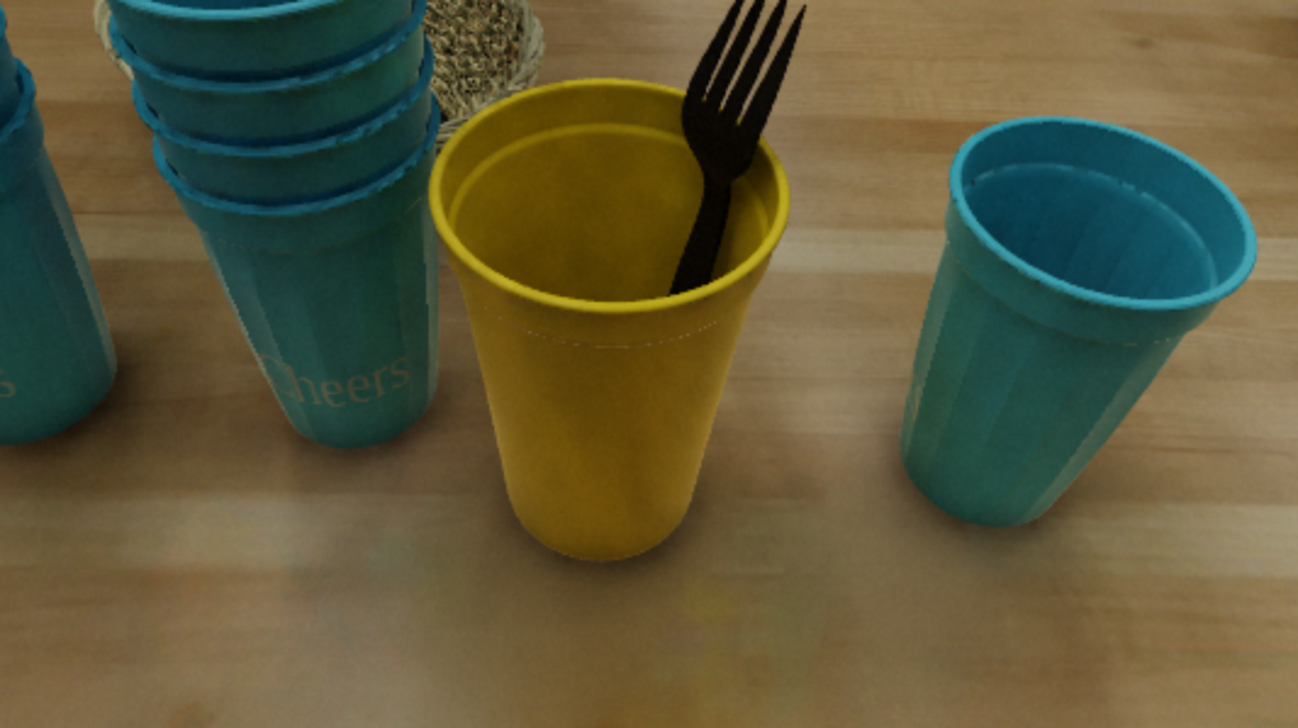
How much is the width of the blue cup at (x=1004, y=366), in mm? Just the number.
69
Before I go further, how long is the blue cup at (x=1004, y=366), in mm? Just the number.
123
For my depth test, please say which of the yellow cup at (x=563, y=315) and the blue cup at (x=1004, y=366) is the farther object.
blue cup
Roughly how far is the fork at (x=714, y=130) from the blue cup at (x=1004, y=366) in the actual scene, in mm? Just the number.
101
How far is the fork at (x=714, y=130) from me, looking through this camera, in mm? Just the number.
252
